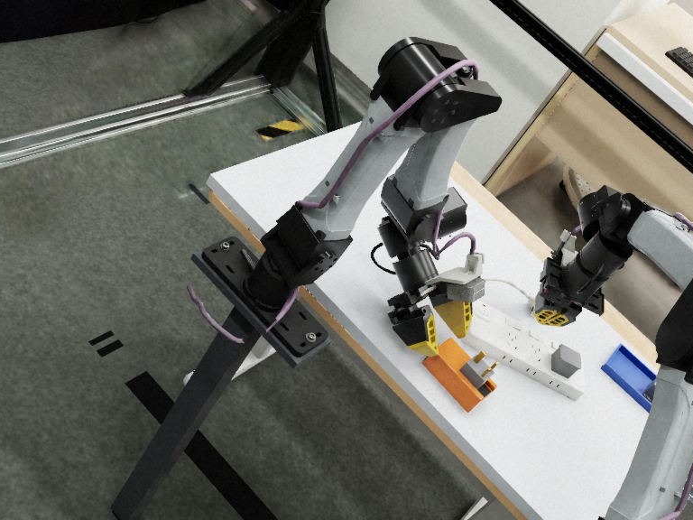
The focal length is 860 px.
> Find the depth of the spot at pixel (345, 478). I need it in meters.
About 1.85 m
> I want to know how far the orange box @ (446, 366) is from the camera. I need it in meters.
About 1.23 m
> Depth of the spot at pixel (112, 460) from the viewer? I need it in meters.
About 1.62 m
